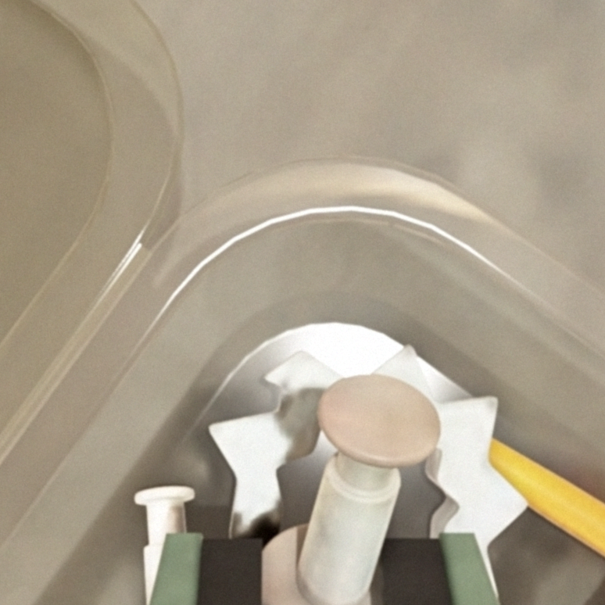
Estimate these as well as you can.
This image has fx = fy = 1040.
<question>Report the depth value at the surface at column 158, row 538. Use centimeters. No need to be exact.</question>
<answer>17 cm.</answer>
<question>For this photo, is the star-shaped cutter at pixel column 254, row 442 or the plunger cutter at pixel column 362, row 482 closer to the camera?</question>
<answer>The plunger cutter.</answer>
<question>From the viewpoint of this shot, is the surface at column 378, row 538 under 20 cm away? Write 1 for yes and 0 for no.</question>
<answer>1</answer>
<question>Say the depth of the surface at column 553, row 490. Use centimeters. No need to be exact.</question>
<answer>18 cm.</answer>
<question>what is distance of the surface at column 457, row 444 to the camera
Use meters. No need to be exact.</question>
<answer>0.17 m.</answer>
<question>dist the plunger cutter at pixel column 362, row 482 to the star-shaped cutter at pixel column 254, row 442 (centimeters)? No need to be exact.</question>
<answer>5 cm.</answer>
